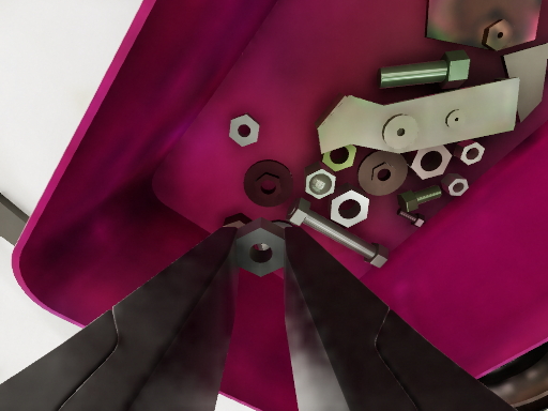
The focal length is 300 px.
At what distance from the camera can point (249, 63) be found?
4.65 inches

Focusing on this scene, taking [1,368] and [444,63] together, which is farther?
[1,368]

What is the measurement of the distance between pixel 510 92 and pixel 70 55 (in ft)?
0.555

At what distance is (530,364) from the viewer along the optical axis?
0.196 m

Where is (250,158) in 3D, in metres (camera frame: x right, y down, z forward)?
(-0.010, -0.021, 0.135)

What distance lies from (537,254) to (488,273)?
17 millimetres

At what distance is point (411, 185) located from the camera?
0.141 meters

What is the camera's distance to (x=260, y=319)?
13.9 centimetres

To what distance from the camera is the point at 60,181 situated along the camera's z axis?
0.235ft

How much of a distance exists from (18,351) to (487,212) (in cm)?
28.3

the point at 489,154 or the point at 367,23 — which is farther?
the point at 489,154

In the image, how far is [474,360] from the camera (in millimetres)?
105

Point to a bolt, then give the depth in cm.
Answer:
(454,61), 10.7 cm

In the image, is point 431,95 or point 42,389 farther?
point 431,95

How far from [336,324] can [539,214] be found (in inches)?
4.70

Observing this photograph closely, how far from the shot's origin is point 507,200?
0.124m

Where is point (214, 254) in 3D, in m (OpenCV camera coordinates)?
(-0.011, 0.009, 0.056)

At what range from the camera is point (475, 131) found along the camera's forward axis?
11.8 cm
